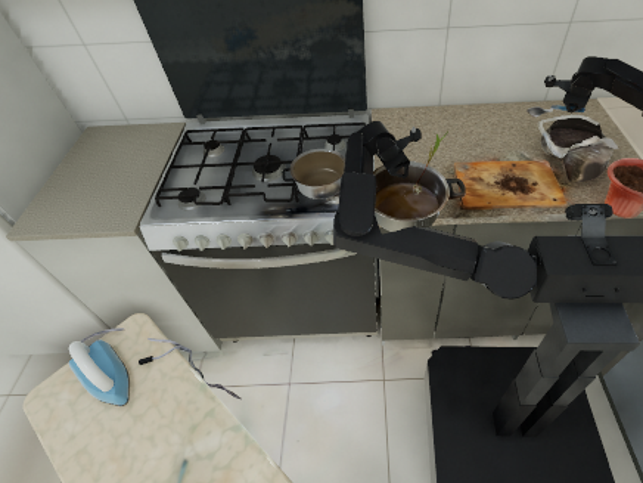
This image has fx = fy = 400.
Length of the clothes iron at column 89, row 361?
0.21 m
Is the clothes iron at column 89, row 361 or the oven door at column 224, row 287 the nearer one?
the clothes iron
